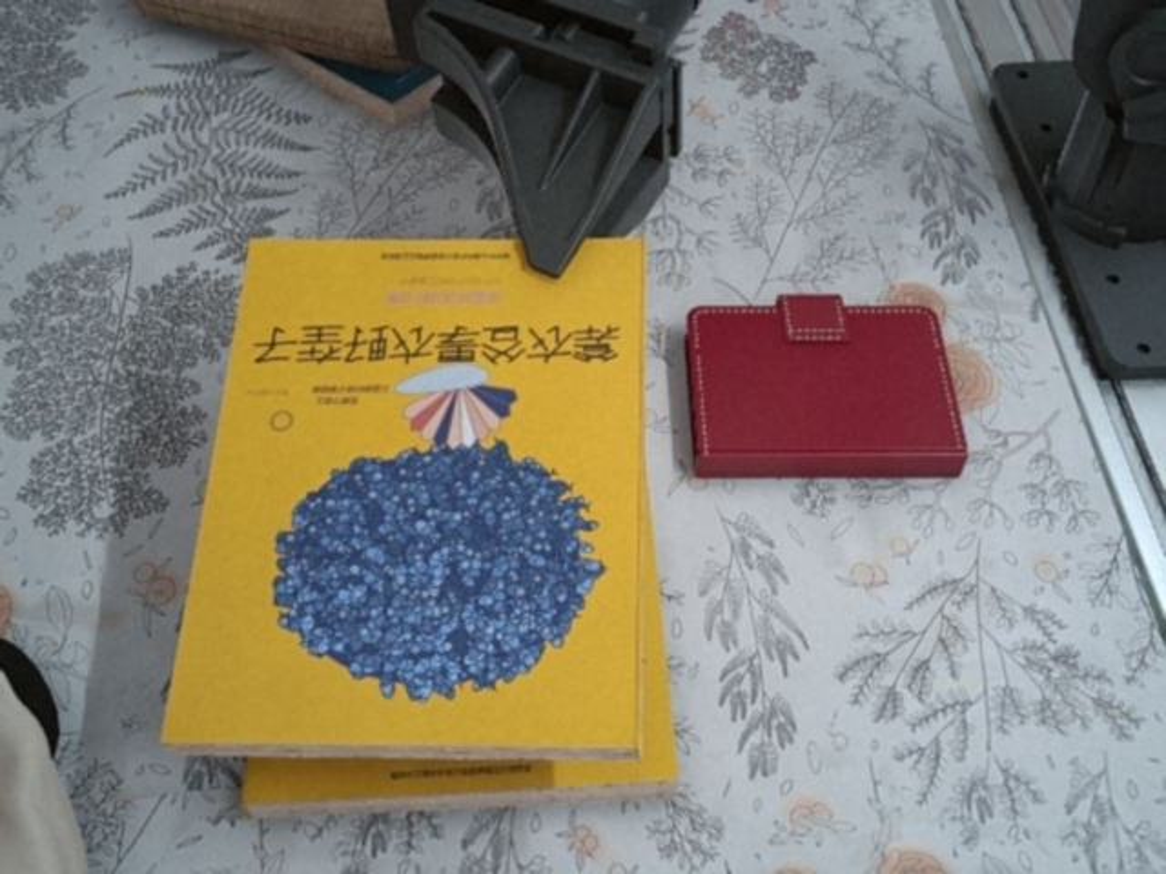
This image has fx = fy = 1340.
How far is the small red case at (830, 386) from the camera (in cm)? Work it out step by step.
Physical size ≈ 10.8 cm
Edges: (687, 386), (954, 386)
Apparent size = 954 − 687 = 267 px
Distance = focal length × physical size / apparent size = 1340 × 10.8 / 267 = 54.2 cm
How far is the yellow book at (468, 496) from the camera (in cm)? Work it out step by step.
Physical size ≈ 14.3 cm
Edges: (206, 493), (644, 499)
Apparent size = √((644 − 206)² + (499 − 493)²) = 438 px
Distance = focal length × physical size / apparent size = 1340 × 14.3 / 438 = 43.7 cm
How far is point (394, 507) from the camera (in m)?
0.431
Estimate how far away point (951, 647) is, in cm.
48.7
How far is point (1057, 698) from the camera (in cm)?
47.5
